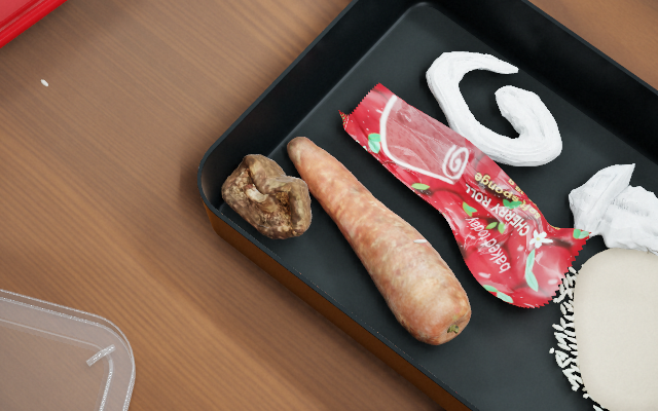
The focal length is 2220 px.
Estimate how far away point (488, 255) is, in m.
1.044
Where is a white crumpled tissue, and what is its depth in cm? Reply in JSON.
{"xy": [527, 121], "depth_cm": 106.8}
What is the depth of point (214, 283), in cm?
105.4
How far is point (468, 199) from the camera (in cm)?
104.7
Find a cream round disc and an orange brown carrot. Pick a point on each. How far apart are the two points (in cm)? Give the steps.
Cream round disc: at (621, 367), depth ≈ 103.0 cm
Orange brown carrot: at (398, 262), depth ≈ 102.4 cm
Difference in the image plane ≈ 11.5 cm
Depth difference = 103.0 - 102.4 = 0.6 cm
Straight-line distance = sqrt(difference in the image plane^2 + depth difference^2) = sqrt(11.5^2 + 0.6^2) = 11.5 cm
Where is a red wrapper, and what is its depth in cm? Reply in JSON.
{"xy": [505, 265], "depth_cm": 104.2}
